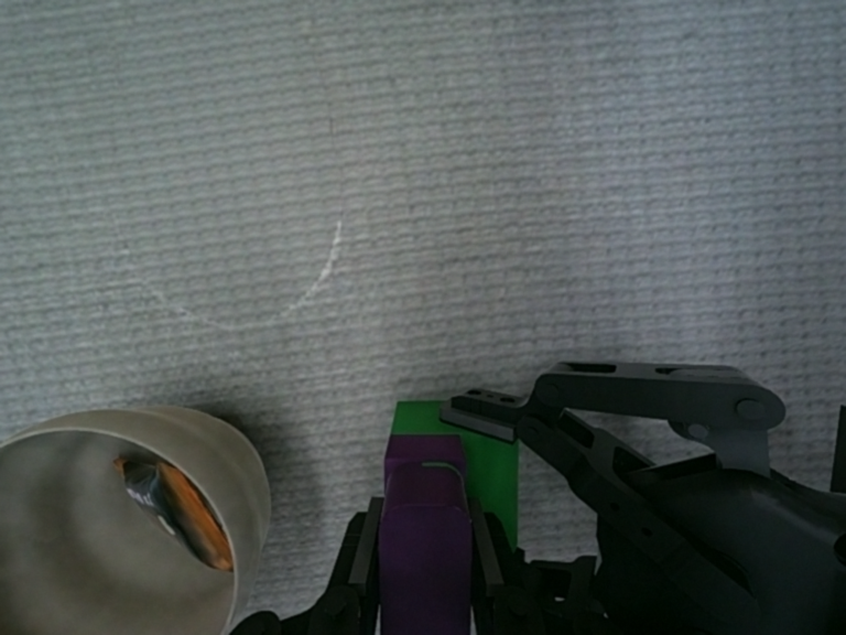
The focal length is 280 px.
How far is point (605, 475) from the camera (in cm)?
9.0
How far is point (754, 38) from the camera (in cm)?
14.4
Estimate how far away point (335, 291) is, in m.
0.154
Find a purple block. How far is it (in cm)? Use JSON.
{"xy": [435, 563], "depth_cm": 8.5}
